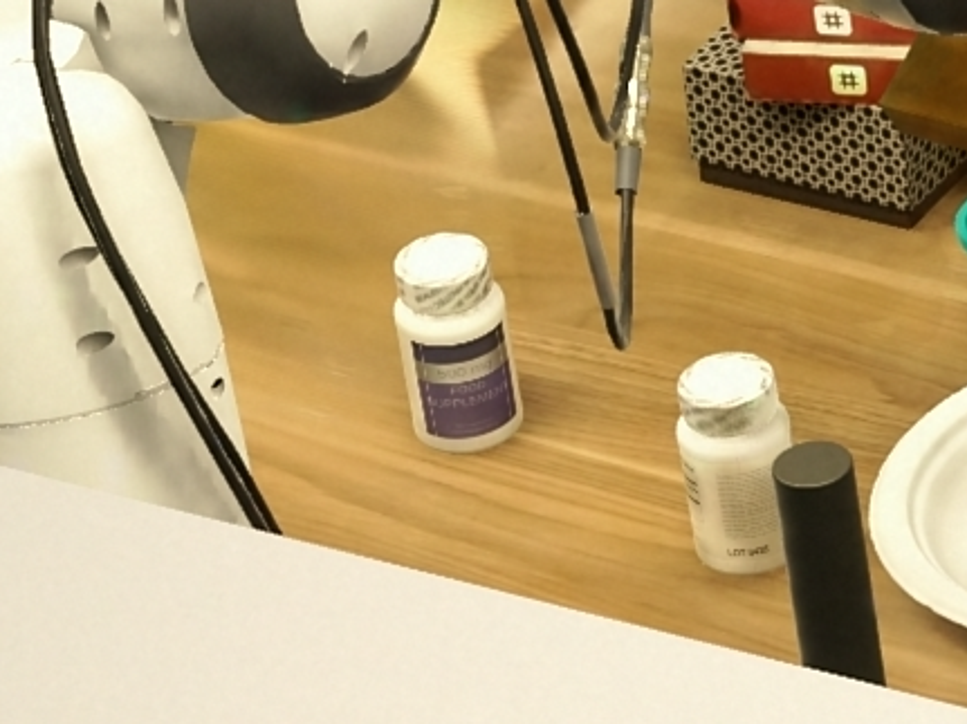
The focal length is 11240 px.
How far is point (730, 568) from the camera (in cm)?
459.1
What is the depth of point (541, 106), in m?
4.901
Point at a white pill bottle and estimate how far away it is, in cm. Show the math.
Location: (454, 388)
Edge pixels: (406, 380), (513, 362)
Apparent size = √((513 − 406)² + (380 − 362)²) = 109 px
Real size ≈ 4.5 cm
Depth = focal length × real size / apparent size = 11240 × 4.5 / 109 = 464.0 cm
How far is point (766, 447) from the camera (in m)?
4.560
